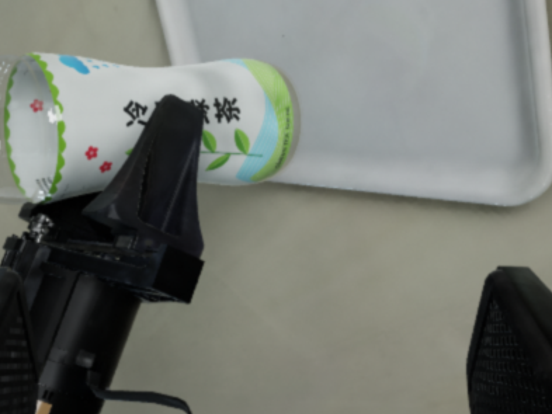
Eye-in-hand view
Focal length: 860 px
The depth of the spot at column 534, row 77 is 0.40 m.
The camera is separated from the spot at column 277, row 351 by 0.64 m.
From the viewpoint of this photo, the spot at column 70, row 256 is 0.38 m away.
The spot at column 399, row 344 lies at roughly 0.55 m from the camera.
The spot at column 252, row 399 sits 0.69 m from the camera.
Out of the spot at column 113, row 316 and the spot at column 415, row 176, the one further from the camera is the spot at column 415, row 176.
